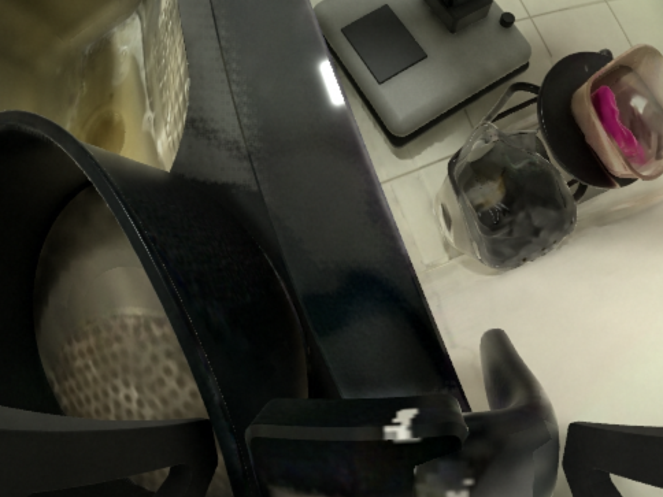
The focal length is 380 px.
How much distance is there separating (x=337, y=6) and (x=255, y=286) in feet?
3.333

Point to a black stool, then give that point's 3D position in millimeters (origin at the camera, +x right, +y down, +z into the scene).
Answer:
[558, 95], at (425, -284, 589)

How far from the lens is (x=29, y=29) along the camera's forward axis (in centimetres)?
34.4

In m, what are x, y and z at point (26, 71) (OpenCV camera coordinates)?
(-0.431, -0.210, 0.371)

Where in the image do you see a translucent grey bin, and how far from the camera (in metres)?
(517,221), 0.690 metres

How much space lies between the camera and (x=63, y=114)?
0.412 metres

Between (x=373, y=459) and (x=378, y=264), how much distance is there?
7.7 cm

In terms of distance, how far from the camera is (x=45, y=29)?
36.4 centimetres

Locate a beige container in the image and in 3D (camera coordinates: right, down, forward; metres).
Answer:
[662, 136], at (0.653, -0.204, 0.530)

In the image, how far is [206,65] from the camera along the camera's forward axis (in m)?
0.166

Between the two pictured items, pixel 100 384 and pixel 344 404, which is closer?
pixel 344 404

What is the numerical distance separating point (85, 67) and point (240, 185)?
1.443ft

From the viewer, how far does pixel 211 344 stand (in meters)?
0.088

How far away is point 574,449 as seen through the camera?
7.0cm

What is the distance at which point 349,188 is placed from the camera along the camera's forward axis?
13.6 centimetres

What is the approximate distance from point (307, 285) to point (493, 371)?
72mm

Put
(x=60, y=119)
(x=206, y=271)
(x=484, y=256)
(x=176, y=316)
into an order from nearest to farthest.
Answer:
(x=176, y=316)
(x=206, y=271)
(x=60, y=119)
(x=484, y=256)

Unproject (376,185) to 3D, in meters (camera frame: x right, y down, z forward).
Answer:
(0.016, -0.022, 0.134)

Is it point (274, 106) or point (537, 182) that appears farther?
point (537, 182)

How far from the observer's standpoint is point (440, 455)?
6.5 cm
